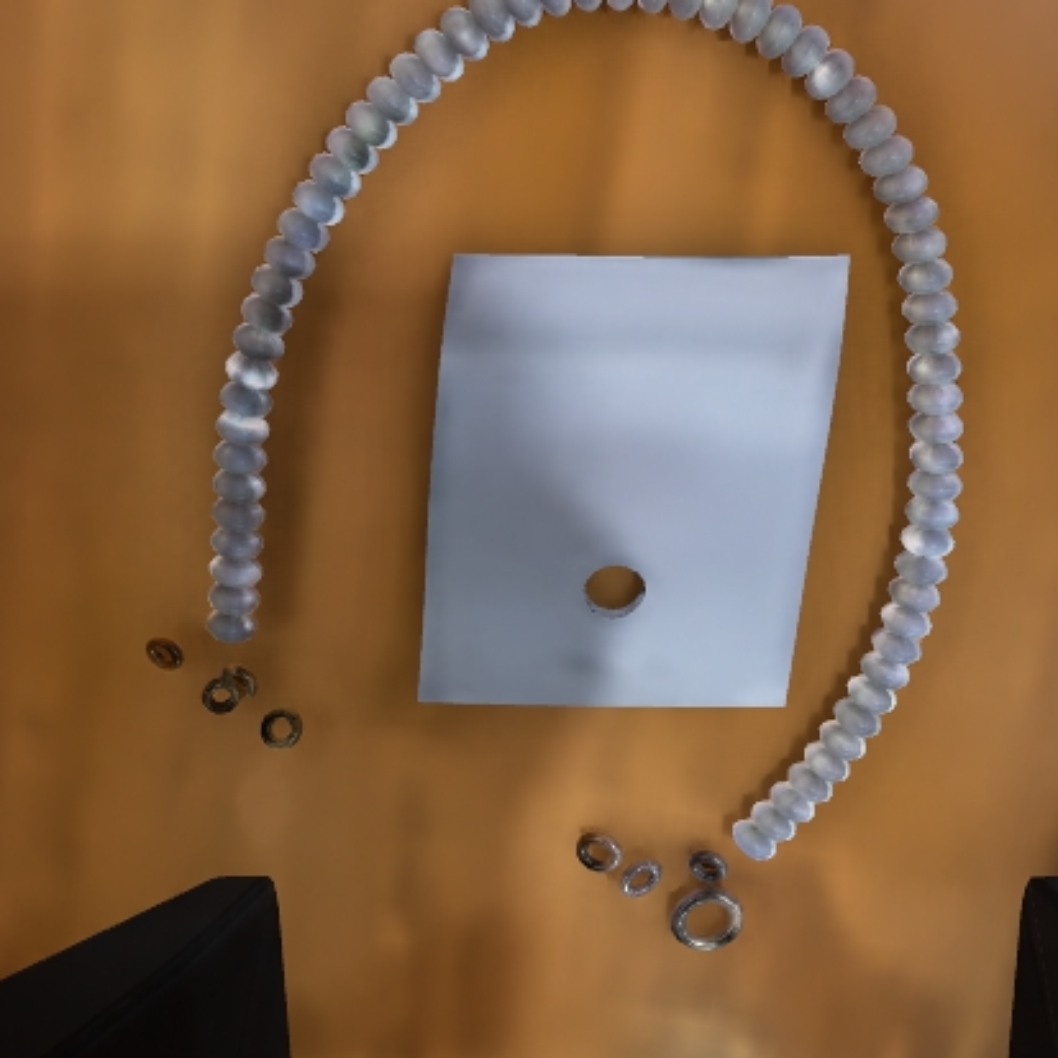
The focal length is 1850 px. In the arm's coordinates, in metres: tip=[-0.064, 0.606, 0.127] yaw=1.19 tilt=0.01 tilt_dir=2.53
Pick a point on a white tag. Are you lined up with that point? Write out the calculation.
White tag: at (675, 454)
Going straight down, the gripper lands at: (641, 551)
Gap right in the image ≈ 0.002 m
Gap up in the image ≈ 0.007 m
Image right, in the arm's axes = (cos(yaw), sin(yaw)) = (cos(1.19), sin(1.19)) = (0.372, 0.928)
Image up, in the arm's axes = (-sin(yaw), cos(yaw)) = (-0.928, 0.372)
Move = gap right × image right + gap up × image up = 0.002 × (0.372, 0.928) + 0.007 × (-0.928, 0.372) = (-0.006, 0.004) m
Goal = tip + move = (-0.064, 0.606) + (-0.006, 0.004) = (-0.070, 0.610) m
Distance to move = √((-0.006)² + 0.004²) = 0.007 m
Lined up (within 0.02 m)? 0.007 < 0.02, so yes
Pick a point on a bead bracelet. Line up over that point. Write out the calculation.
Bead bracelet: at (231, 608)
Going straight down, the gripper lands at: (641, 551)
Gap right in the image ≈ -0.031 m
Gap up in the image ≈ -0.005 m
Image right, in the arm's axes = (cos(yaw), sin(yaw)) = (cos(1.19), sin(1.19)) = (0.372, 0.928)
Image up, in the arm's axes = (-sin(yaw), cos(yaw)) = (-0.928, 0.372)
Move = gap right × image right + gap up × image up = -0.031 × (0.372, 0.928) + (-0.005) × (-0.928, 0.372) = (-0.007, -0.031) m
Goal = tip + move = (-0.064, 0.606) + (-0.007, -0.031) = (-0.071, 0.575) m
Distance to move = √((-0.007)² + (-0.031)²) = 0.032 m
Lined up already (within 0.02 m)? 0.032 ≥ 0.02, so no
